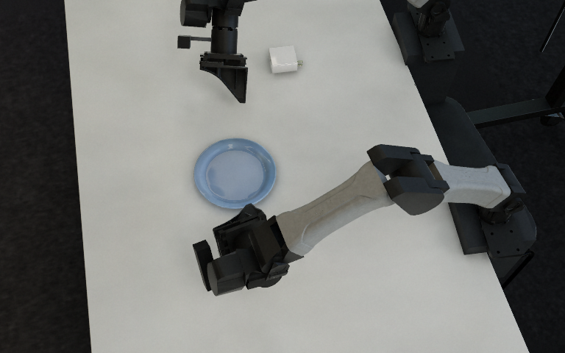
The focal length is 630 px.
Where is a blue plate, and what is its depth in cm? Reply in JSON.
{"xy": [215, 174], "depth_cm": 135.7}
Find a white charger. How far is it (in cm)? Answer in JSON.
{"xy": [287, 62], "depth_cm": 148.8}
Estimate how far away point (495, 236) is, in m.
1.25
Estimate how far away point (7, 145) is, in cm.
227.1
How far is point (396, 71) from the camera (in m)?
1.52
